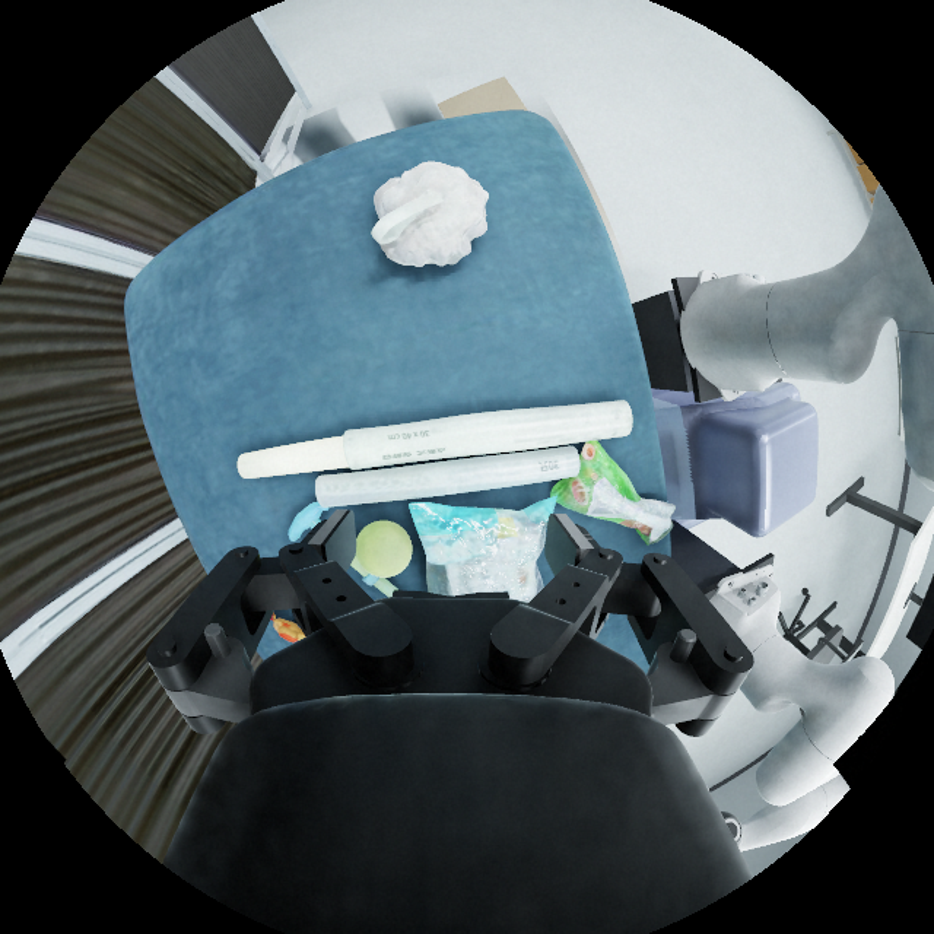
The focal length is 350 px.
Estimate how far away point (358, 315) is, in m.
0.36
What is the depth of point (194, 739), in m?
0.31
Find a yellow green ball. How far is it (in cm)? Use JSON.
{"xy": [386, 561], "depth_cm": 35.9}
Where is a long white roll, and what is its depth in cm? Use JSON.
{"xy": [421, 444], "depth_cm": 36.1}
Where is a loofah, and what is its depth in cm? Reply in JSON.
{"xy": [432, 196], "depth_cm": 25.2}
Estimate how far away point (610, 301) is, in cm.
36.1
